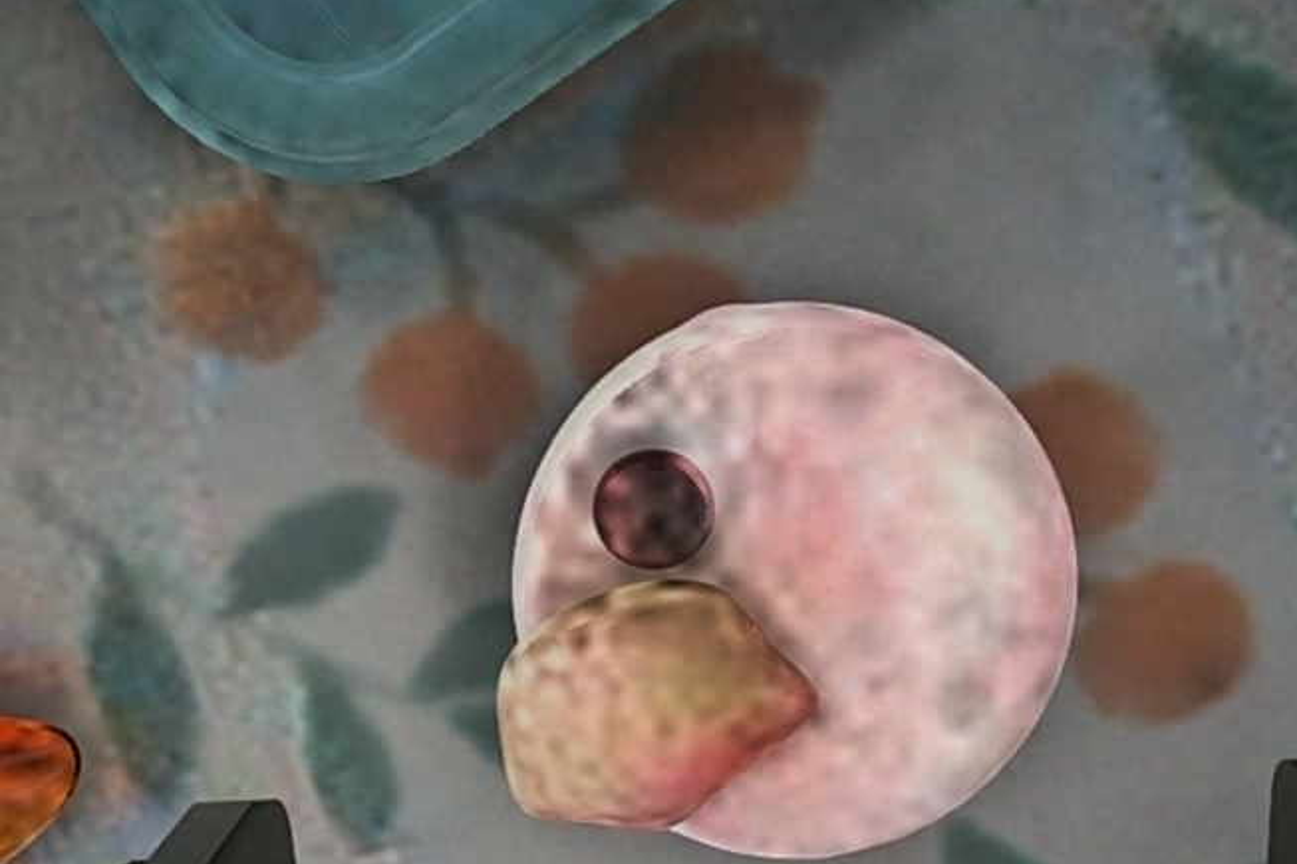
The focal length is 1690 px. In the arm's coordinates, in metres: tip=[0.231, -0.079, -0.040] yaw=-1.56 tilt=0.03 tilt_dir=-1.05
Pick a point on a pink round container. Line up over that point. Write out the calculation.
Pink round container: pixel (753, 471)
Going straight down, the gripper lands at: (769, 724)
Error right in the picture ≈ -0.001 m
Error up in the picture ≈ 0.027 m
Picture right, in the arm's axes = (cos(yaw), sin(yaw)) = (cos(-1.56), sin(-1.56)) = (0.011, -1.000)
Picture up, in the arm's axes = (-sin(yaw), cos(yaw)) = (1.000, 0.011)
Move = error right × picture right + error up × picture up = -0.001 × (0.011, -1.000) + 0.027 × (1.000, 0.011) = (0.027, 0.001) m
New position = tip + move = (0.231, -0.079) + (0.027, 0.001) = (0.258, -0.078) m
Length of the move = √(0.027² + 0.001²) = 0.027 m
Lined up before moving (within 0.02 m)? 0.027 ≥ 0.02, so no
